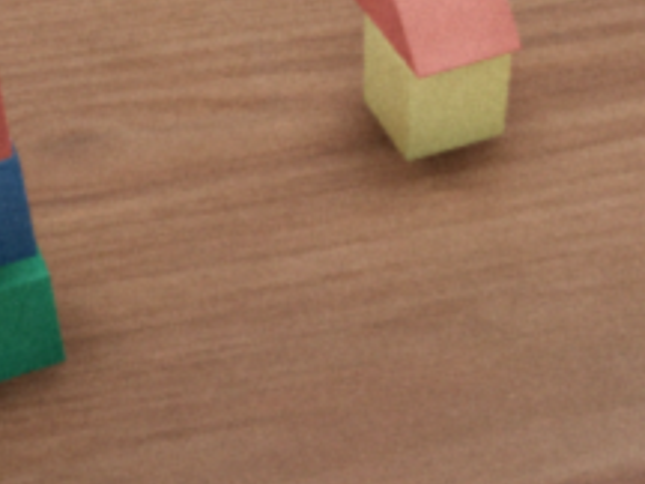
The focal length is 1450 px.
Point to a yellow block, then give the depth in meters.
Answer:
(407, 118), 0.368 meters

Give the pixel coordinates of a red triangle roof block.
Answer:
(407, 7)

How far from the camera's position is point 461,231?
1.183 ft

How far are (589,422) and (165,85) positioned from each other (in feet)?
0.51

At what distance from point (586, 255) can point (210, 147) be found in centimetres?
10.2

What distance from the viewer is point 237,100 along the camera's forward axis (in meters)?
0.40

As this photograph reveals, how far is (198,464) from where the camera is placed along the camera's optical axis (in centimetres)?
31.0

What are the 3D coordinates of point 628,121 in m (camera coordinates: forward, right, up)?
(0.391, 0.081, 0.032)

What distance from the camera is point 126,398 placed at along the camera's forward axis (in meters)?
0.32

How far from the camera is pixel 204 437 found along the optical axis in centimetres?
31.5

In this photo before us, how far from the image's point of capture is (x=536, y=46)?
41.4 centimetres

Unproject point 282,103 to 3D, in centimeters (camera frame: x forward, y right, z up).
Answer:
(39.7, -1.1, 3.8)

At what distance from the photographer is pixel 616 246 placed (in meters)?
0.36

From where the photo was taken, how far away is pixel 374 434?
1.035 ft
